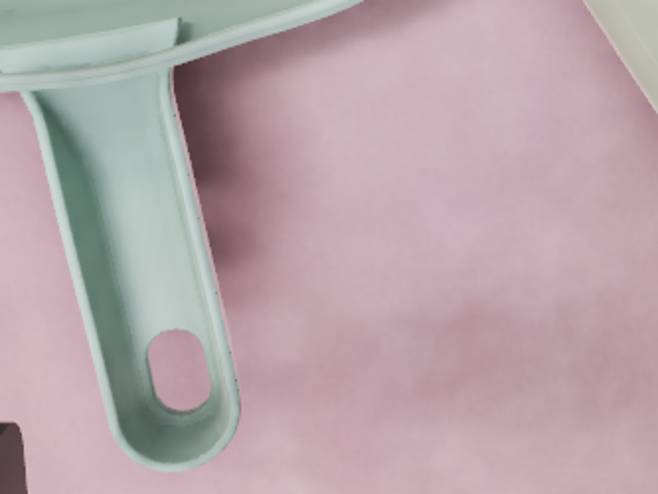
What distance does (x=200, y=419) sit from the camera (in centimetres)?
21.7

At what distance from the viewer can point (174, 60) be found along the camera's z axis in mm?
191

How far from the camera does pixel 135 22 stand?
20.5 centimetres

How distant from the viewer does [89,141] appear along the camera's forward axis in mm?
203

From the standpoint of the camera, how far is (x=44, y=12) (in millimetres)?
214

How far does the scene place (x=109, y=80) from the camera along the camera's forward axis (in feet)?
0.629

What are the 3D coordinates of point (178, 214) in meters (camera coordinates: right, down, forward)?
(-0.026, -0.006, 0.208)

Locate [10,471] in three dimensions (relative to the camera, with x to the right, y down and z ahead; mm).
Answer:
(-37, 26, 142)

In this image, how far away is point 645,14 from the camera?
0.199 meters

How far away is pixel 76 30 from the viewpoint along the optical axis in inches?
8.09

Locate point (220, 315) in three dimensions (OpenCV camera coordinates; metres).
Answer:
(-0.018, 0.012, 0.203)

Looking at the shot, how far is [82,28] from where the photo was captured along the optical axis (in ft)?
0.676
